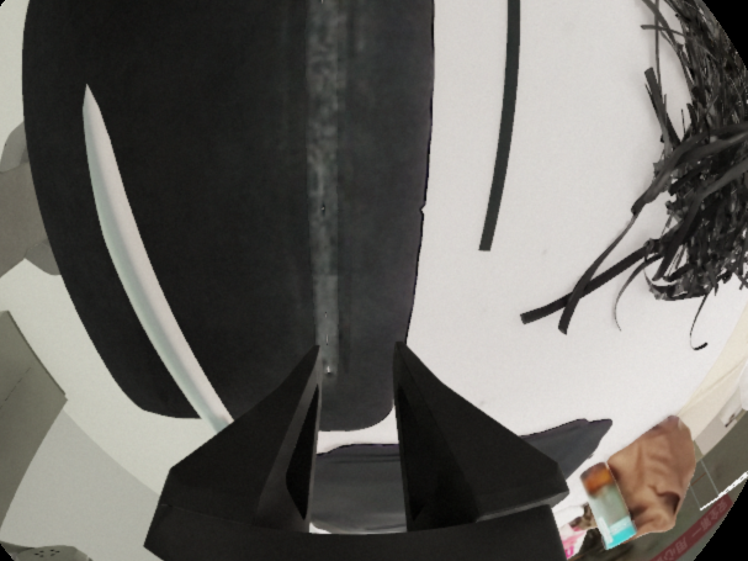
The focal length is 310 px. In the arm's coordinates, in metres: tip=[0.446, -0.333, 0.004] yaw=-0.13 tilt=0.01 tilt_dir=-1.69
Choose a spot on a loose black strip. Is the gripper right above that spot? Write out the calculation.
Loose black strip: at (611, 273)
Spot straight below the gripper: (355, 261)
Gap right in the picture: about 0.195 m
Gap up in the picture: about -0.003 m
Picture right, in the arm's axes = (cos(yaw), sin(yaw)) = (cos(-0.13), sin(-0.13)) = (0.992, -0.130)
Picture up, in the arm's axes = (-sin(yaw), cos(yaw)) = (0.130, 0.992)
Move = gap right * picture right + gap up * picture up = 0.195 * (0.992, -0.130) + (-0.003) * (0.130, 0.992) = (0.193, -0.028) m
New position = tip + move = (0.446, -0.333) + (0.193, -0.028) = (0.639, -0.361) m
Distance to move = sqrt(0.193^2 + (-0.028)^2) = 0.195 m
Lined up (within 0.02 m)? 0.195 >= 0.02, so no
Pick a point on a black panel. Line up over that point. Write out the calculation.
Black panel: at (292, 201)
Spot straight below the gripper: (355, 261)
Gap right in the picture: about -0.035 m
Gap up in the picture: about 0.037 m
Picture right, in the arm's axes = (cos(yaw), sin(yaw)) = (cos(-0.13), sin(-0.13)) = (0.992, -0.130)
Picture up, in the arm's axes = (-sin(yaw), cos(yaw)) = (0.130, 0.992)
Move = gap right * picture right + gap up * picture up = -0.035 * (0.992, -0.130) + 0.037 * (0.130, 0.992) = (-0.030, 0.041) m
New position = tip + move = (0.446, -0.333) + (-0.030, 0.041) = (0.416, -0.292) m
Distance to move = sqrt((-0.030)^2 + 0.041^2) = 0.051 m
Already lined up (within 0.02 m)? 0.051 >= 0.02, so no
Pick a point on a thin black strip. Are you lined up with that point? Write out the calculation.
Thin black strip: at (512, 65)
Spot straight below the gripper: (355, 261)
Gap right in the picture: about 0.083 m
Gap up in the picture: about 0.120 m
Picture right, in the arm's axes = (cos(yaw), sin(yaw)) = (cos(-0.13), sin(-0.13)) = (0.992, -0.130)
Picture up, in the arm's axes = (-sin(yaw), cos(yaw)) = (0.130, 0.992)
Move = gap right * picture right + gap up * picture up = 0.083 * (0.992, -0.130) + 0.120 * (0.130, 0.992) = (0.098, 0.108) m
New position = tip + move = (0.446, -0.333) + (0.098, 0.108) = (0.544, -0.225) m
Distance to move = sqrt(0.098^2 + 0.108^2) = 0.146 m
Lined up (within 0.02 m)? 0.146 >= 0.02, so no
